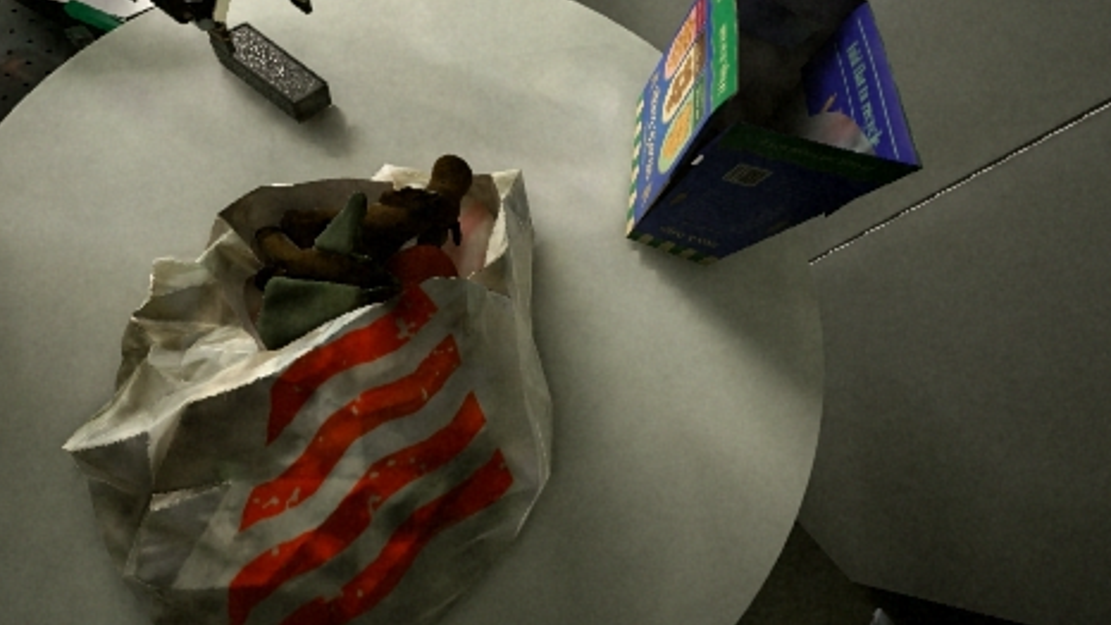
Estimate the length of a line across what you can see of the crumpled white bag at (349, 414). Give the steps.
True size: about 36.6 cm
Edges: (212, 227), (474, 586)
Size in pixels = sqrt((474 - 212)^2 + (586 - 227)^2) = 444 px
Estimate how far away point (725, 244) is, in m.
0.512
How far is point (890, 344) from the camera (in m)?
0.944
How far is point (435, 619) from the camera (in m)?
0.342
